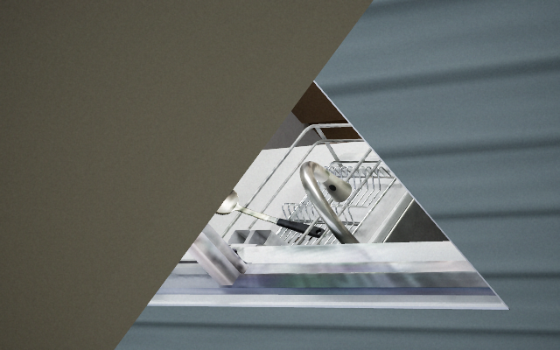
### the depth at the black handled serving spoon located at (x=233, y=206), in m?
5.0 m

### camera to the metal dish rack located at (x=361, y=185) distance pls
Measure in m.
4.8 m

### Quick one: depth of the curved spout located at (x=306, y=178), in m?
4.3 m

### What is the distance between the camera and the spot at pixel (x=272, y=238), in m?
4.8 m

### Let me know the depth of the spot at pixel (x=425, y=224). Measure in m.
4.8 m

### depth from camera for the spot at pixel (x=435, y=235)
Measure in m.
4.8 m

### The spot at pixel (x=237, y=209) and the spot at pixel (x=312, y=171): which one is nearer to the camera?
The spot at pixel (x=312, y=171)

